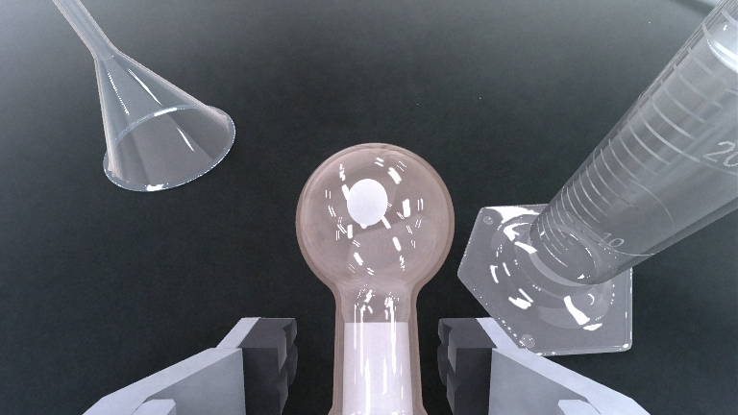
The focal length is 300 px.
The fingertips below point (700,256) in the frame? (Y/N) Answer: Y.
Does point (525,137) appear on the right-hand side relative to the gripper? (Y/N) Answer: Y
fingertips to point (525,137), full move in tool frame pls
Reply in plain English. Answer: Measured from the fingertips in the gripper's own frame, point (525,137) lies 0.083 metres right, 0.067 metres up and 0.076 metres forward.
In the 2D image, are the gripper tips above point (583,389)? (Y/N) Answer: Y.
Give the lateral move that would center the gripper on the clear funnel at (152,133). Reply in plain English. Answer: Seen from the wrist camera, the clear funnel at (152,133) is offset from the fingertips by 0.095 metres left.
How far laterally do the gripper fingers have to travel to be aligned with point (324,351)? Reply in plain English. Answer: Relative to the jaws, the side-to-side position of point (324,351) is 0.014 metres left.
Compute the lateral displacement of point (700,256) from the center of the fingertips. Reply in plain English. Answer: Measured left/right from the fingertips, point (700,256) sits 0.130 metres right.
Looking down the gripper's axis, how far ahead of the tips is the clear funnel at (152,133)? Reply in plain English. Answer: For the fingertips to be even with the clear funnel at (152,133), the arm must advance 0.050 metres.
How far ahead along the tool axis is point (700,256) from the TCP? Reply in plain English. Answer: Along the gripper's pointing direction, point (700,256) lies ahead of the fingertips by 0.030 metres.
